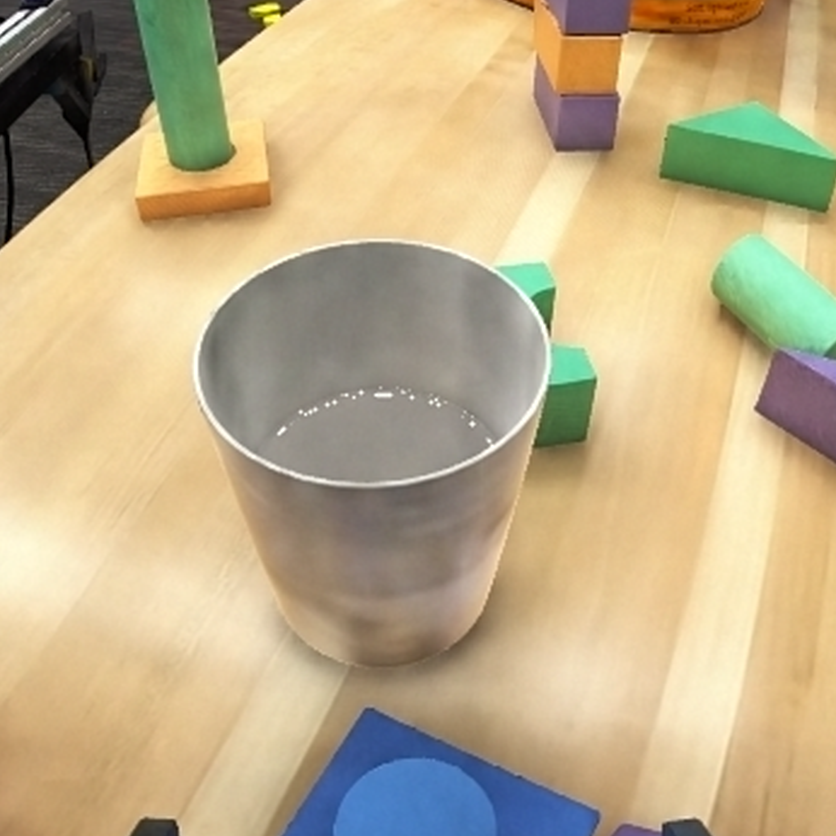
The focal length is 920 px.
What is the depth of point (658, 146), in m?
0.55
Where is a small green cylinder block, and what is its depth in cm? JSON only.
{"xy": [825, 327], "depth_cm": 37.7}
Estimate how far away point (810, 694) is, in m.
0.29
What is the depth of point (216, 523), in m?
0.35
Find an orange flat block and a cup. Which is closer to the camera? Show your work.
Orange flat block: at (155, 196), depth ≈ 48.3 cm
Cup: at (392, 547), depth ≈ 23.4 cm
Depths: 23.4 < 48.3
Answer: cup
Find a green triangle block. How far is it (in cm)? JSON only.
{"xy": [742, 163], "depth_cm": 50.1}
